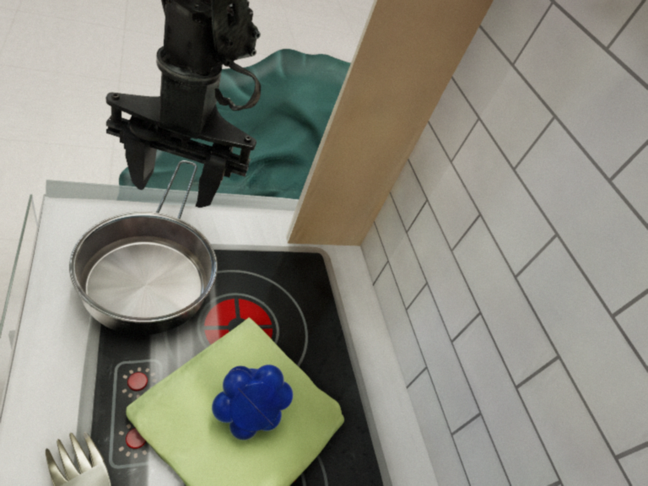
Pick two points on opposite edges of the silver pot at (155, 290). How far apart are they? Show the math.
Real size: about 9.5 cm
Opposite edges: (123, 213), (196, 311)
Size in the image = sqrt((196 - 123)^2 + (311 - 213)^2) = 122 px
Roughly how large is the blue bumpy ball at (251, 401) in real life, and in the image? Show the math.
Real size: about 4.8 cm
Opposite edges: (232, 434), (272, 365)
Size in the image = sqrt((272 - 232)^2 + (434 - 365)^2) = 80 px
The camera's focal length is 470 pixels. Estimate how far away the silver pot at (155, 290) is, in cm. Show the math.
Depth = focal length * real size / size in the image = 470 * 9.5 / 122 = 36.6 cm
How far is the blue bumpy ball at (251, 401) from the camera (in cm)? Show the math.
Depth = focal length * real size / size in the image = 470 * 4.8 / 80 = 28.2 cm
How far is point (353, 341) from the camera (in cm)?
38.6
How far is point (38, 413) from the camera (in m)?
0.28
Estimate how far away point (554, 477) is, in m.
0.24
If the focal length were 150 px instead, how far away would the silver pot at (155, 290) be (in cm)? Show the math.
Depth = focal length * real size / size in the image = 150 * 9.5 / 122 = 11.7 cm
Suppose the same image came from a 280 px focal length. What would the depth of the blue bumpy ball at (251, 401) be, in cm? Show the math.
Depth = focal length * real size / size in the image = 280 * 4.8 / 80 = 16.8 cm
